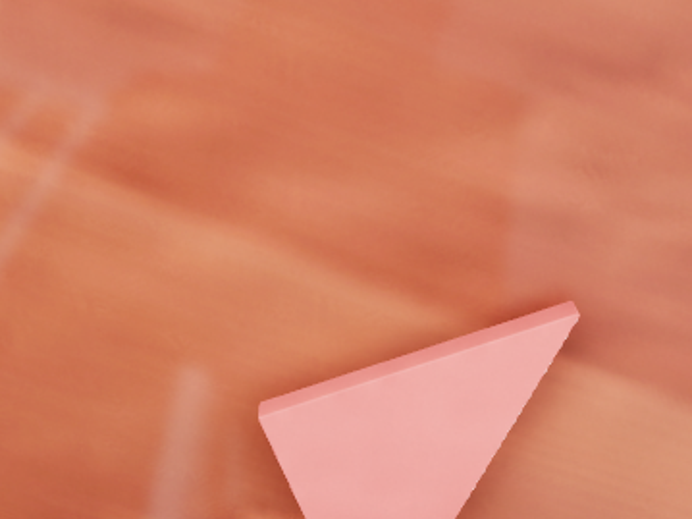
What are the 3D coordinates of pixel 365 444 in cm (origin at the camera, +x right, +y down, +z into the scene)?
(0.3, 3.0, 17.8)

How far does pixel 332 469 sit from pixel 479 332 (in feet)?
0.108

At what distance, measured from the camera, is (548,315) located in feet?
0.565

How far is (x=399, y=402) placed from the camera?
0.175 m

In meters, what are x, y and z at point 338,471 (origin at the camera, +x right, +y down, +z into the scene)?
(-0.001, 0.035, 0.180)

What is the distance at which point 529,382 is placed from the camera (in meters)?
0.174

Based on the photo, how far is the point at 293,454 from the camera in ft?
0.586

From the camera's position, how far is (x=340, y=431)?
6.97 inches

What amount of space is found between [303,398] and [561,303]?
4.3 cm

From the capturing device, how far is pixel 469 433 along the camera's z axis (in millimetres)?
178

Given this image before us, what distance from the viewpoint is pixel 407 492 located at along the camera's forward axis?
0.182m

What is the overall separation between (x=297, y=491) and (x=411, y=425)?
0.022 m

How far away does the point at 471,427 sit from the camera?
0.582 feet

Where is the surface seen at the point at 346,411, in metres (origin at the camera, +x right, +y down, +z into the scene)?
(0.000, 0.024, 0.176)

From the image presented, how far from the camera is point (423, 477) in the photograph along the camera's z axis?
0.594 ft
